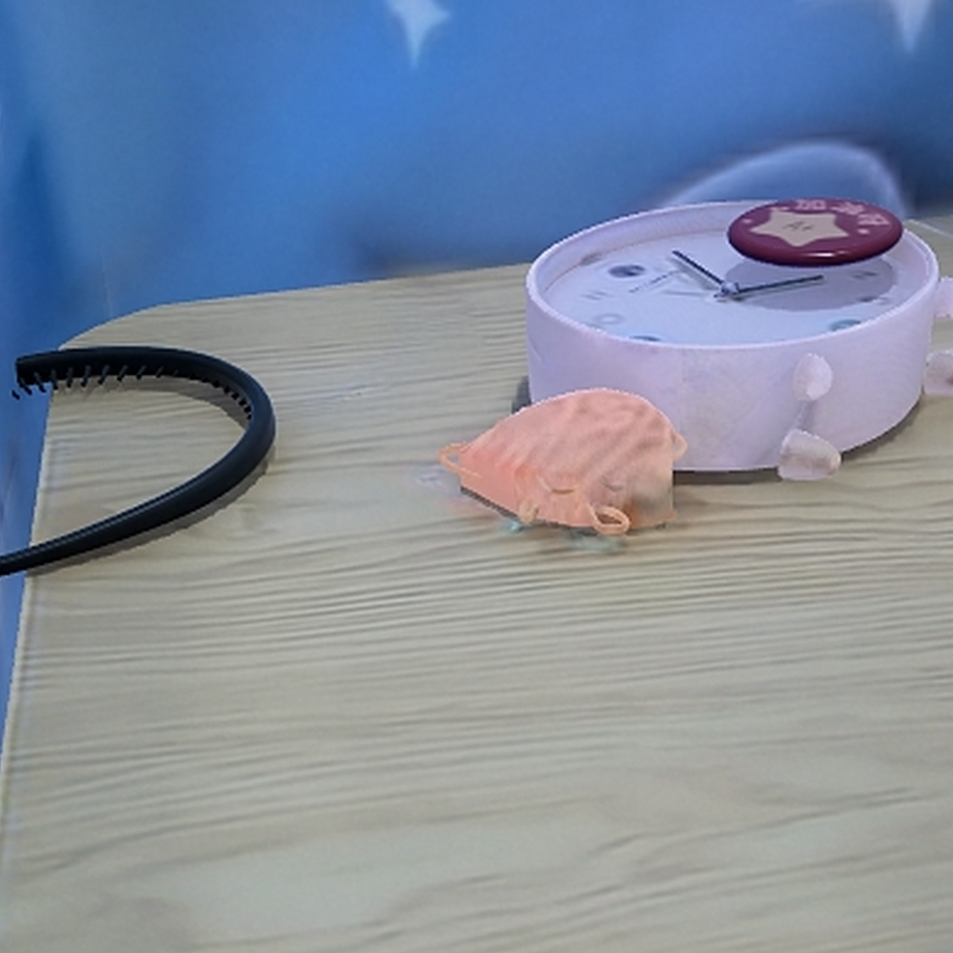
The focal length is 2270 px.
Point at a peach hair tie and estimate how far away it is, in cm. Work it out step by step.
Pixel: (603, 469)
Edges: (553, 521), (570, 392)
Apparent size = sqrt((570 - 553)^2 + (521 - 392)^2) = 130 px
Physical size ≈ 3.5 cm
Distance from the camera = focal length * physical size / apparent size = 2270 * 3.5 / 130 = 61.1 cm
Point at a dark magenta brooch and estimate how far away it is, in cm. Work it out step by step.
Pixel: (807, 225)
Edges: (726, 232), (904, 232)
Apparent size = 904 - 726 = 178 px
Physical size ≈ 5.2 cm
Distance from the camera = focal length * physical size / apparent size = 2270 * 5.2 / 178 = 66.3 cm
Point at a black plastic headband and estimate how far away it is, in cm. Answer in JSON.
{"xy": [88, 537], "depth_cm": 61.9}
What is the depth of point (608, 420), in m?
0.607
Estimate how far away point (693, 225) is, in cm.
72.2
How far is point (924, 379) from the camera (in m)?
0.668
